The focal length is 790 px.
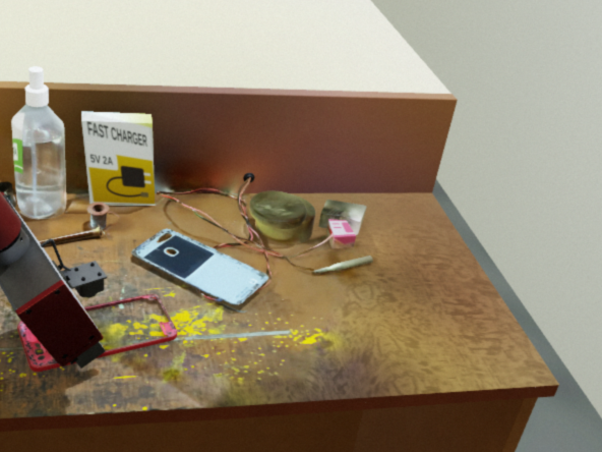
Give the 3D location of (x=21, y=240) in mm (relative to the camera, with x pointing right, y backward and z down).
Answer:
(-236, -663, 13)

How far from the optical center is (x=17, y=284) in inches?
25.41

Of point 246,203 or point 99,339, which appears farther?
point 246,203

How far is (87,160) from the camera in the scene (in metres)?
0.982

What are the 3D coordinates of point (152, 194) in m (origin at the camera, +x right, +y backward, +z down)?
(-0.197, -1.040, -0.041)

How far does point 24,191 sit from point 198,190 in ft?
0.762

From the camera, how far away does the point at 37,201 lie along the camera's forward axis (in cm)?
97.0

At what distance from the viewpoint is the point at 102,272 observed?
74.7 centimetres

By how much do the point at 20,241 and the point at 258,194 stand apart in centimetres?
41.8

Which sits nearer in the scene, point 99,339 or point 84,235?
point 99,339

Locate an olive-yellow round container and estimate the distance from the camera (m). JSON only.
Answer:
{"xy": [274, 224], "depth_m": 0.992}

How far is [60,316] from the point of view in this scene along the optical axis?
0.651 m

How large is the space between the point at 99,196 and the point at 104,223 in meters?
0.057

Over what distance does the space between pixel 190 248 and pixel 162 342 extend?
163mm

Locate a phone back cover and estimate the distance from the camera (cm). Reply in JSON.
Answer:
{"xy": [203, 276], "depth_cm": 93.2}

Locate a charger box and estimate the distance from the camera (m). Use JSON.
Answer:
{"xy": [123, 181], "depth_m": 1.016}

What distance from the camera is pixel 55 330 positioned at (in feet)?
2.154

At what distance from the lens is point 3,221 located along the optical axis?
635mm

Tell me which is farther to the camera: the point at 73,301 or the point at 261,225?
the point at 261,225

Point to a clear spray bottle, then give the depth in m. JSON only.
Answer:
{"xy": [48, 175], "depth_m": 0.954}

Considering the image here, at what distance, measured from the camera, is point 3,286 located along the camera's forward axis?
64.7cm
